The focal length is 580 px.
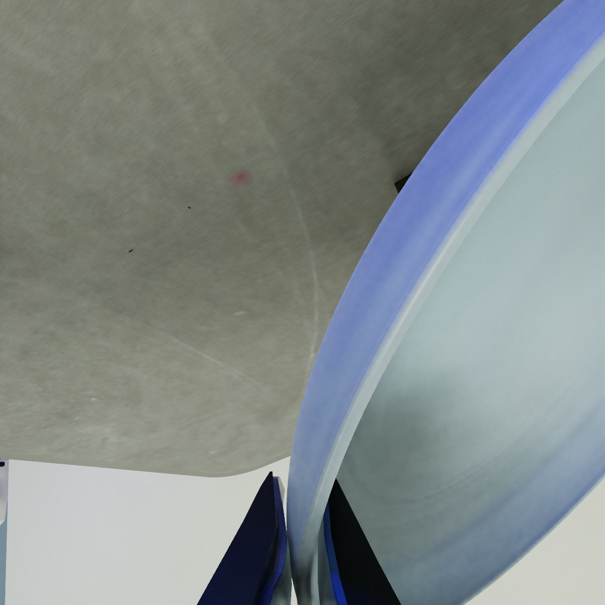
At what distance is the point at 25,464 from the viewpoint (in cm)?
124.6

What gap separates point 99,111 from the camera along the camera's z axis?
0.26m

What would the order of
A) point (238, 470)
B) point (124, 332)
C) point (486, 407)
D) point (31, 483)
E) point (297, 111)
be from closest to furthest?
point (486, 407) < point (297, 111) < point (124, 332) < point (238, 470) < point (31, 483)

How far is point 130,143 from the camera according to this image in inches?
11.17

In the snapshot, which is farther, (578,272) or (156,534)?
(156,534)

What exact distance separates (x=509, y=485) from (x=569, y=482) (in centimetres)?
2.5

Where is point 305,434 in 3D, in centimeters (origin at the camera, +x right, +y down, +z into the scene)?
(0.1, 2.0, 8.9)

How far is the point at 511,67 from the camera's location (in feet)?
0.25

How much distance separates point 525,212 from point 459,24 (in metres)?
0.18

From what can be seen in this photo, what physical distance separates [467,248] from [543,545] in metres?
0.65

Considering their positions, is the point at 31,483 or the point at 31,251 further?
the point at 31,483

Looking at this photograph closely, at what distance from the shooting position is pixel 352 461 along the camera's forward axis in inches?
5.35

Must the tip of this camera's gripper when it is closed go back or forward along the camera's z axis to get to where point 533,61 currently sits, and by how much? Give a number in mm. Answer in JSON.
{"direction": "back", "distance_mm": 43}

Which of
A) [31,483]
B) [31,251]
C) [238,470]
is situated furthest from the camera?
[31,483]

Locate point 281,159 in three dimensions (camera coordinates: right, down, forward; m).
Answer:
(-0.011, -0.077, 0.315)

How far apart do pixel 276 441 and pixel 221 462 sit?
0.313 ft

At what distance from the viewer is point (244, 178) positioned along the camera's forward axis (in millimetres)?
322

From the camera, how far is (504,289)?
0.450 feet

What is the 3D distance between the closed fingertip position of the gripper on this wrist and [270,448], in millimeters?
717

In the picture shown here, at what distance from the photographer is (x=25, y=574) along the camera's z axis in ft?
3.74

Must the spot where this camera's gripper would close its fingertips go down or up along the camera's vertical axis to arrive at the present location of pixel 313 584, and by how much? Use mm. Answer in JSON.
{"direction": "down", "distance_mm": 26}

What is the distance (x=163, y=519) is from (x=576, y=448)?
34.98 inches

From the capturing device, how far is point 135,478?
1.05 meters

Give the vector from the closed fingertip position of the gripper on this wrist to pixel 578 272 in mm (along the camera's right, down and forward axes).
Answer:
(76, -43, 44)

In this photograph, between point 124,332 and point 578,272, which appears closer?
point 578,272

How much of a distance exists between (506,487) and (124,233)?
9.67 inches

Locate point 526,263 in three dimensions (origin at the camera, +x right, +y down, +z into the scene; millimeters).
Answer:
(53, -9, 137)
